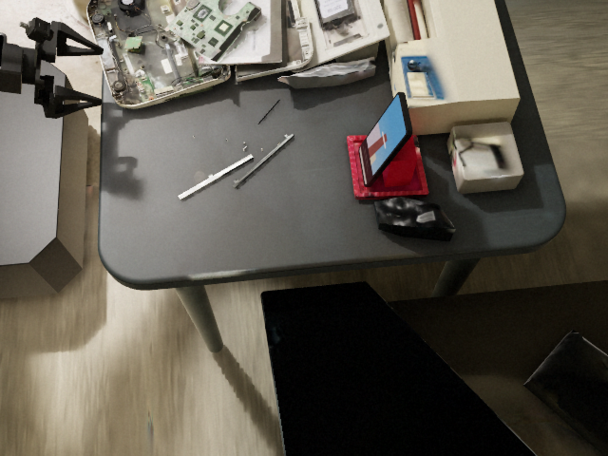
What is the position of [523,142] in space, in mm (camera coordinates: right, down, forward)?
(377, -147, 1162)

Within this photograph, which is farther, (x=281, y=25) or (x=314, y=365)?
(x=281, y=25)

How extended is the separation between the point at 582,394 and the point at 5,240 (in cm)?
129.7

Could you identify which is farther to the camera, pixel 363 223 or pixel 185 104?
pixel 185 104

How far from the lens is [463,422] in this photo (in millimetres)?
1018

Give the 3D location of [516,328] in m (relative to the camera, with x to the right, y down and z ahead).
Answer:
(0.377, 0.178, 1.204)

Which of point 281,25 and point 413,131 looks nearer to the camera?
point 413,131

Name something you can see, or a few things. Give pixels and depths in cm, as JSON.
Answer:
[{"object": "black phone", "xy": [397, 121], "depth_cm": 101.2}, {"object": "long metal bracket", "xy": [275, 149], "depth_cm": 115.3}, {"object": "green motherboard", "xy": [215, 27], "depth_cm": 121.8}, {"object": "small off-white box", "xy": [481, 158], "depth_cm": 109.6}]

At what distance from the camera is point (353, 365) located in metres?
1.055

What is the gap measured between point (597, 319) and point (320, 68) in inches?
26.20

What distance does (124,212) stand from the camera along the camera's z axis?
1.105 m

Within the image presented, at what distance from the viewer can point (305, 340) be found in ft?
3.514

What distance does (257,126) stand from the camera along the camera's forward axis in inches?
46.27

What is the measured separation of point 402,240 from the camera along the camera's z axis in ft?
3.555

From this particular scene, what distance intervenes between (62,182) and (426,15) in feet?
3.272

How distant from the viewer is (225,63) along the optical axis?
1.191 metres

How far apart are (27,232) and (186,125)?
0.672m

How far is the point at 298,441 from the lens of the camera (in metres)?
1.006
